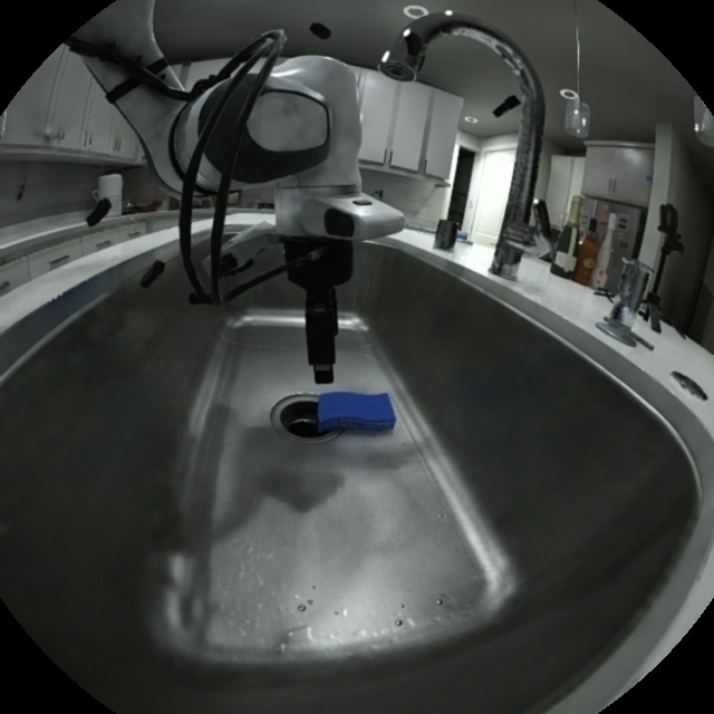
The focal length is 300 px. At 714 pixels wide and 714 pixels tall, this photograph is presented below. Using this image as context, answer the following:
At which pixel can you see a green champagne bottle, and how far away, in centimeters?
[565,266], 81.4 centimeters

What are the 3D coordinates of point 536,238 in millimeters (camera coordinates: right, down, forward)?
(225, -150, 306)

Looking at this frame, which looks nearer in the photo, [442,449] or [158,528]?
[158,528]

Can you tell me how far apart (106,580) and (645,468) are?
402 mm

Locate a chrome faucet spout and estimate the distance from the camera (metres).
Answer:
[402, 65], 0.219 metres

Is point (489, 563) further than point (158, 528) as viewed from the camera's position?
Yes

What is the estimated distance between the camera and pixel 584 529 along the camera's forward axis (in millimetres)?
169

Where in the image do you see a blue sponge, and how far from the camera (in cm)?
(378, 417), 41.5 cm

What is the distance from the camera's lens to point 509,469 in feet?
0.92

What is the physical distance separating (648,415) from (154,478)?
0.45 m

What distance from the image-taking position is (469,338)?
0.38 m

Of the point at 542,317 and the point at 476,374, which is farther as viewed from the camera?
the point at 476,374

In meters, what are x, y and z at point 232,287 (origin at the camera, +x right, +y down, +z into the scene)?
(-0.293, -0.164, 0.644)

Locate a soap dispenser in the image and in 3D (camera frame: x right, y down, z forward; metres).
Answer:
[628,292], at (0.262, -0.062, 0.196)

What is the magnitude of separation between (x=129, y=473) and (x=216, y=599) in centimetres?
13.7

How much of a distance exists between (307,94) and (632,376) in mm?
320

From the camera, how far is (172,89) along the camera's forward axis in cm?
14.3

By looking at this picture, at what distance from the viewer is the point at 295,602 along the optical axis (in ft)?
0.64

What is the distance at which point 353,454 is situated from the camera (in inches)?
15.04

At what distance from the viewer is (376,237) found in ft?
0.76

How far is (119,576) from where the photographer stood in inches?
5.27

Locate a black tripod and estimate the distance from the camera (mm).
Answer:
(671,239), 372 mm
